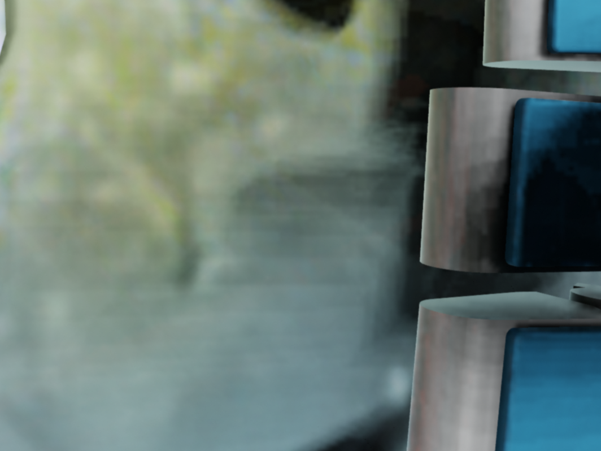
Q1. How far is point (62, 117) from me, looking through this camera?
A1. Roughly 0.115 m.

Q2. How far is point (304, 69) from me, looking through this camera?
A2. Roughly 0.131 m.

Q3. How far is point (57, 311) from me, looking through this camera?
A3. Roughly 0.119 m.

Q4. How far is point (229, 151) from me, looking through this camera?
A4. Roughly 0.127 m.

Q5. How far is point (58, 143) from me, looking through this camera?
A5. Roughly 0.115 m.

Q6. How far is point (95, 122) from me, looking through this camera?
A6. Roughly 0.117 m.

